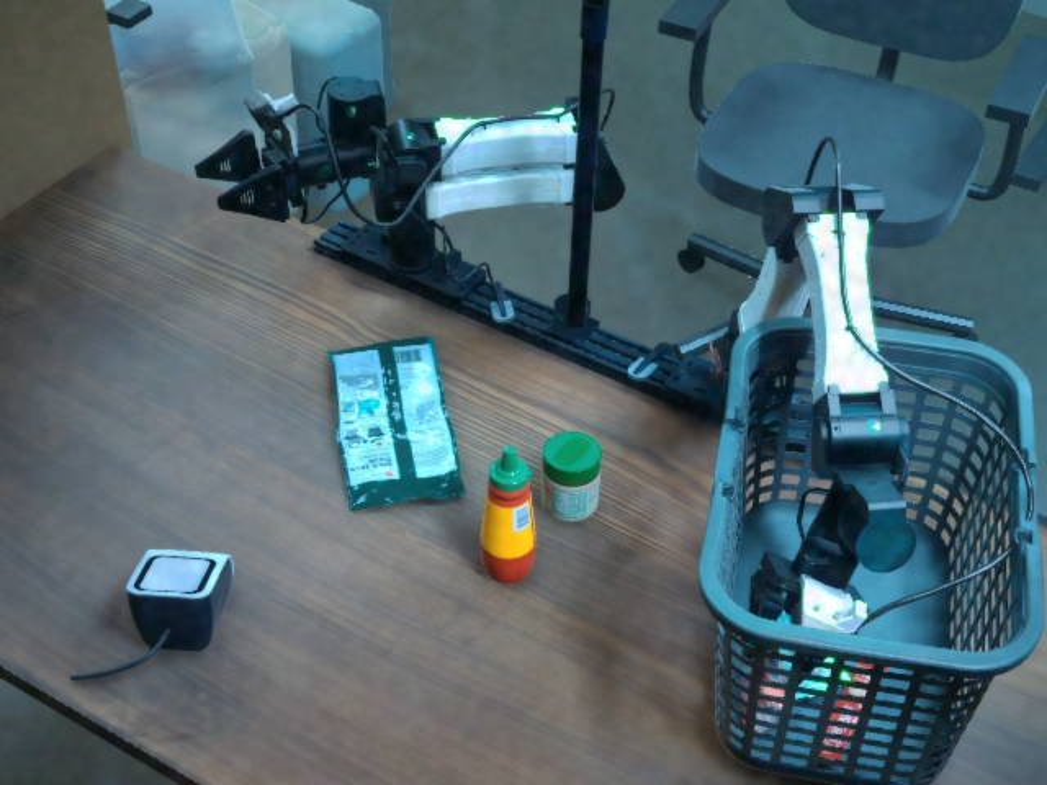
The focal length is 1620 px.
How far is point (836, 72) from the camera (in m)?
3.113
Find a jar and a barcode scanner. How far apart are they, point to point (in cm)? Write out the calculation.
Jar: pixel (578, 499), depth ≈ 183.3 cm
Barcode scanner: pixel (157, 587), depth ≈ 170.4 cm
Gap in the image plane ≈ 45.5 cm
Depth gap = 183.3 − 170.4 = 12.9 cm
Total distance = √(gap in the image plane² + depth gap²) = √(45.5² + 12.9²) = 47.3 cm
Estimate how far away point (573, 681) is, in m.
1.695
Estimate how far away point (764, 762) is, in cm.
157.3
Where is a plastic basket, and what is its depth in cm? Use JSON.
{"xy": [921, 744], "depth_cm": 161.2}
